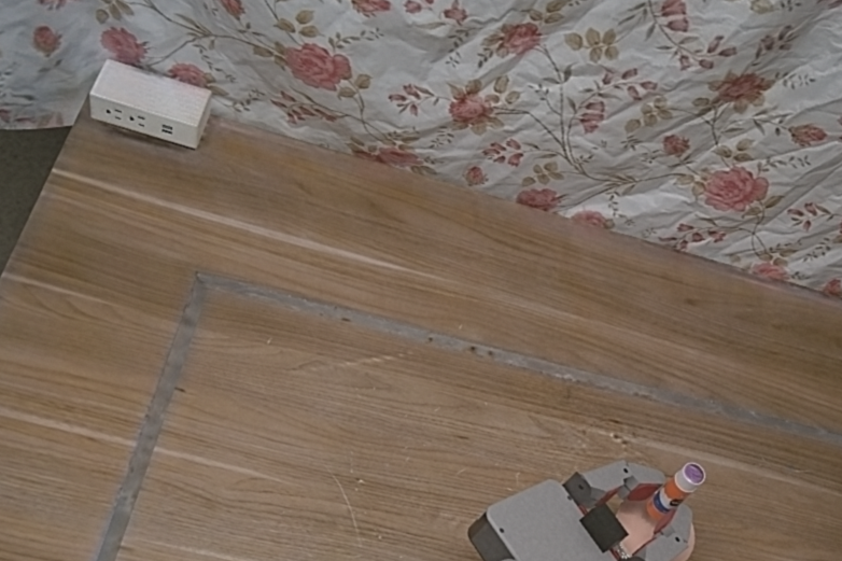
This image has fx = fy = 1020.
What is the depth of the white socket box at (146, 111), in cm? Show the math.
Real size ~ 8.4 cm
Endpoints: (140, 134), (158, 74)
Size in pixels = sqrt((158 - 140)**2 + (134 - 74)**2) = 63 px
Distance = focal length * real size / size in pixels = 1020 * 8.4 / 63 = 136.0 cm
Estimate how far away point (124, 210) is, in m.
1.303
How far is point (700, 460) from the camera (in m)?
1.378
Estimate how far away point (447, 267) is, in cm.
140.9
